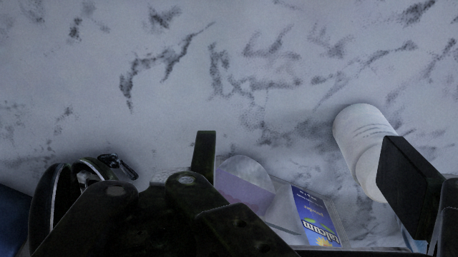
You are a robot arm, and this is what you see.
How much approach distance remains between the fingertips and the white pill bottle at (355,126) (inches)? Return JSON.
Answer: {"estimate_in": 7.9}
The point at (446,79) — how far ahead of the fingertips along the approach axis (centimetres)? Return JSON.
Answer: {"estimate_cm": 23.9}
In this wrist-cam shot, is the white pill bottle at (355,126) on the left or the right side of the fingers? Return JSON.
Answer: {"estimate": "right"}
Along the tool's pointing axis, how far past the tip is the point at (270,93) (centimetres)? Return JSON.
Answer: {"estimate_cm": 23.9}
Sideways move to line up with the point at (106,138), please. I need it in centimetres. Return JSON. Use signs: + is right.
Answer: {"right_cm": -14.7}
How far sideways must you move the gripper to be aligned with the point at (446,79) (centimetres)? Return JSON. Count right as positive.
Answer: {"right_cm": 18.6}
